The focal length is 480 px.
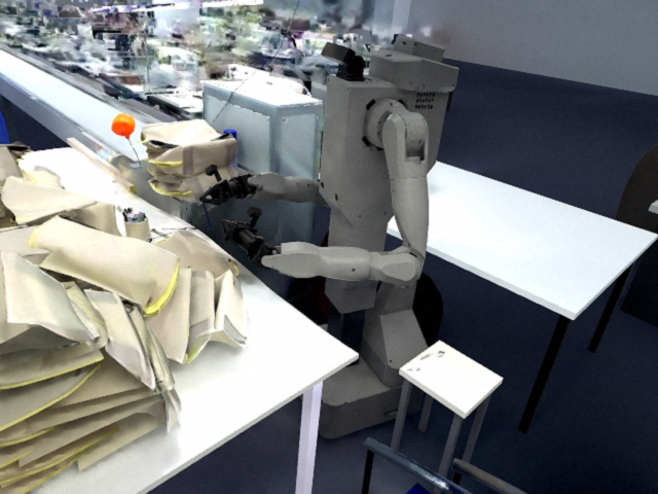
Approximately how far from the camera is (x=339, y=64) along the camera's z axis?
1556 mm

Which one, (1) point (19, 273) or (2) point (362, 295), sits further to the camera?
(2) point (362, 295)

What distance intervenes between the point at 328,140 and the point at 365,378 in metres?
1.01

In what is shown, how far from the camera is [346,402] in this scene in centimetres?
192.7

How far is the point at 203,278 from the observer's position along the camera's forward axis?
149.2cm

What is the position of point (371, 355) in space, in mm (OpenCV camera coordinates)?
(185, 470, 2089)

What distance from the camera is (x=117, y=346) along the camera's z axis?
38.80 inches

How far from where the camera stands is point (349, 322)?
1.99 meters

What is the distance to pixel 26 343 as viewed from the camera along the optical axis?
0.80 m

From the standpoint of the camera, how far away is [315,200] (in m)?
2.04

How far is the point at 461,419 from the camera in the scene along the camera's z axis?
1685 millimetres

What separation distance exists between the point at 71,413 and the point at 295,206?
1.67 meters

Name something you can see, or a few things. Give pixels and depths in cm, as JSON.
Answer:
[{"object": "orange rounded bulb", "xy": [126, 121], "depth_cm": 214.0}, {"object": "white stool", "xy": [459, 381], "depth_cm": 177.2}, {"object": "pouch", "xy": [89, 254], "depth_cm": 128.6}]

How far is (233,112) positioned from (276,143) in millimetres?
342

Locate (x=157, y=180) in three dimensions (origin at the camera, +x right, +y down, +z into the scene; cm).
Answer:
(-73.9, -28.6, 208.4)

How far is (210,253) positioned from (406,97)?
0.87 metres

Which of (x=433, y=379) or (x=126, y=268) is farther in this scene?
(x=433, y=379)

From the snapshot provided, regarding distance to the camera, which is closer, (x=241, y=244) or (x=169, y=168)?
(x=241, y=244)
